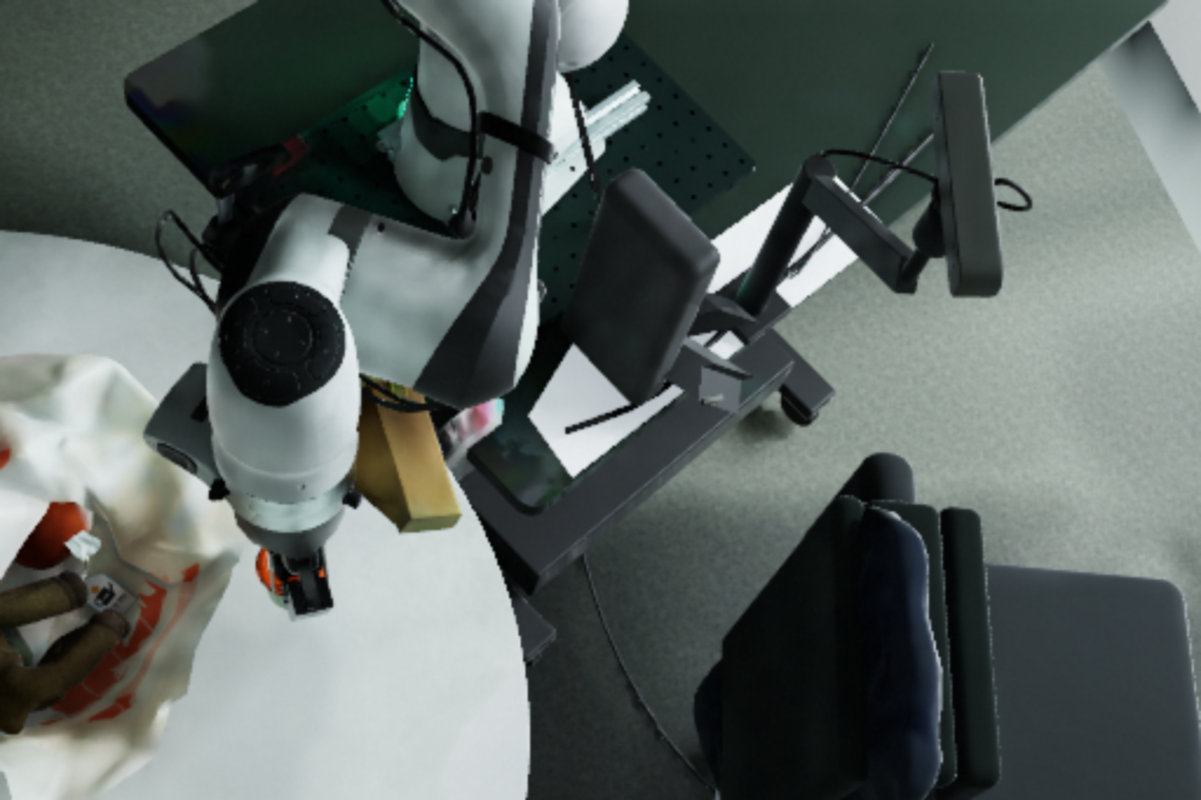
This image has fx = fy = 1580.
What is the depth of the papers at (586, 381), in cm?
159.6
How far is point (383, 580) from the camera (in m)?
1.38
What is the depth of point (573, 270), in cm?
158.8
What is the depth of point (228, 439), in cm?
91.5
